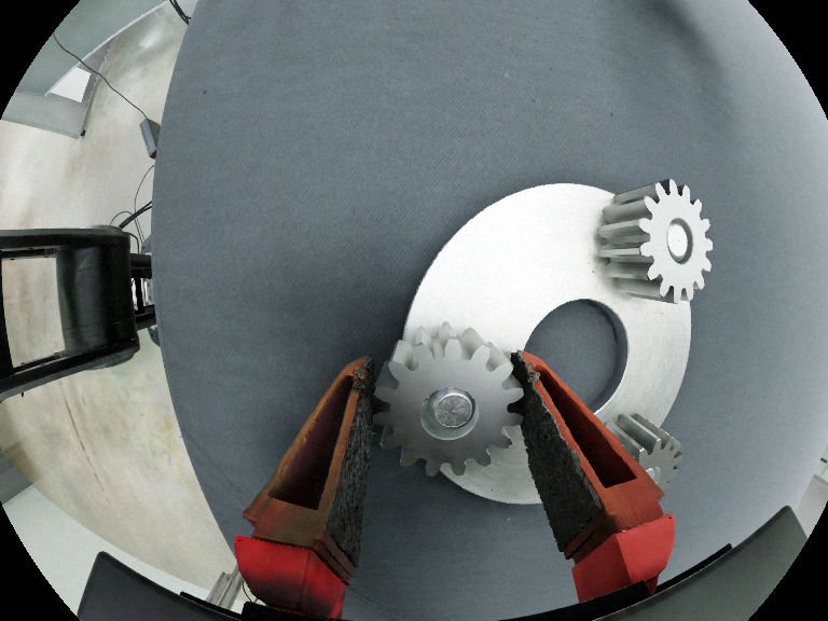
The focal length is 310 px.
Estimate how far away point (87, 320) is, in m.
0.236
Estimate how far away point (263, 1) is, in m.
0.090
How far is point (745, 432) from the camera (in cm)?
12.9
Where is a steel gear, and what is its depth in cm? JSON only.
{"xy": [406, 404], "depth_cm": 8.0}
